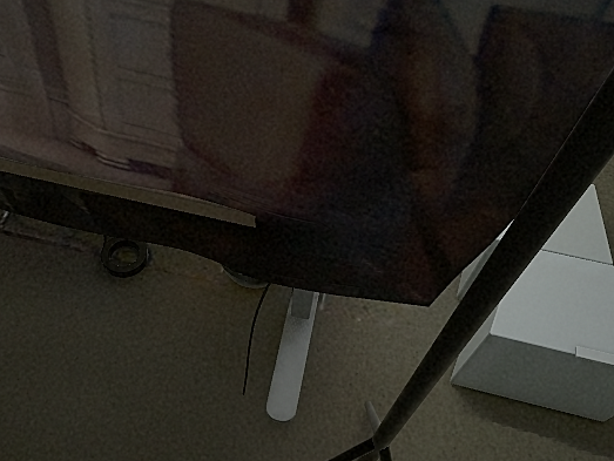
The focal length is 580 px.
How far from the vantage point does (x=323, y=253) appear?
66.2 centimetres

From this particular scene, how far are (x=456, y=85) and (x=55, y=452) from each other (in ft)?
4.04

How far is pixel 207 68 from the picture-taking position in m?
0.50

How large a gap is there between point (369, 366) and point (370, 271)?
83.6 centimetres

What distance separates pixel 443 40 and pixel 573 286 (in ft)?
3.40

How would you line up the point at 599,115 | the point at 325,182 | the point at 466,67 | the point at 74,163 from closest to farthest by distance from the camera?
the point at 599,115, the point at 466,67, the point at 325,182, the point at 74,163

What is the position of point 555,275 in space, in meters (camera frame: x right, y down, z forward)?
(0.545, 0.100, 1.323)

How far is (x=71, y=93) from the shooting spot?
547 mm

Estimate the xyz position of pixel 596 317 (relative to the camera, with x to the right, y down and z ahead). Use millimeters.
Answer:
(608, 185, 1269)

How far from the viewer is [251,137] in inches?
21.38

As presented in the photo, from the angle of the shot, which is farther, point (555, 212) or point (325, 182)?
point (325, 182)

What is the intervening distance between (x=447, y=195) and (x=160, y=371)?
1049 millimetres

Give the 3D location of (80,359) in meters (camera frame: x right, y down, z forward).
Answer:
(-0.572, 0.326, 1.399)

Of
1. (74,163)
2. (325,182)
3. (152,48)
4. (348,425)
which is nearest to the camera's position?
(152,48)

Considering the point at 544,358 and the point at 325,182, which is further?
the point at 544,358

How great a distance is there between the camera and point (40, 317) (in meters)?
1.46

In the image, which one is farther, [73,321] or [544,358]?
[73,321]

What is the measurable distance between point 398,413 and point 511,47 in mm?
457

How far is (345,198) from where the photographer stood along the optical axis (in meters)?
0.57

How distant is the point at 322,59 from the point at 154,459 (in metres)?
1.11

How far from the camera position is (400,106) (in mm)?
481

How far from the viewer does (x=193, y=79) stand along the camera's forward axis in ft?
1.67

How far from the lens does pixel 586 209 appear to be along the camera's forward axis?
144.1cm
